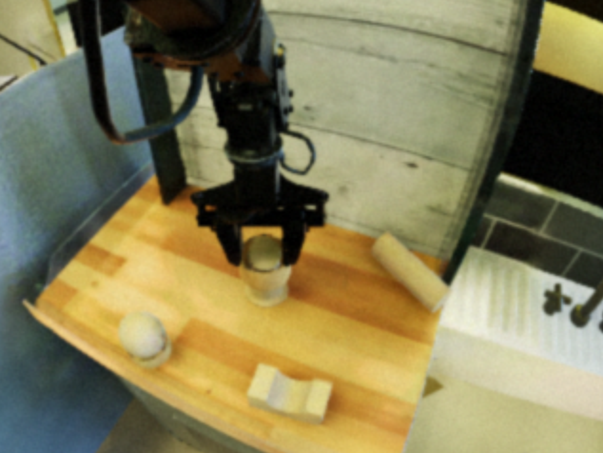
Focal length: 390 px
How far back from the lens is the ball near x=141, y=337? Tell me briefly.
I'd say 284 millimeters.
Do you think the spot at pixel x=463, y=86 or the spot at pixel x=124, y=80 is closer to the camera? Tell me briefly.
The spot at pixel x=463, y=86.
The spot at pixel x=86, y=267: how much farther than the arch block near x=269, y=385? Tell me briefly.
About 106 millimeters.
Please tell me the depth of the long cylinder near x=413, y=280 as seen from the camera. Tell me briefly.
Around 362 millimeters.
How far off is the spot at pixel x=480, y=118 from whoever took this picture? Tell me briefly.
It's about 291 millimeters away.
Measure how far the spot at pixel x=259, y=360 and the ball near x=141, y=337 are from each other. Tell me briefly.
Close to 104 millimeters.
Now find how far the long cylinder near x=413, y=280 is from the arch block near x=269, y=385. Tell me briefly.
Somewhere around 170 millimeters.
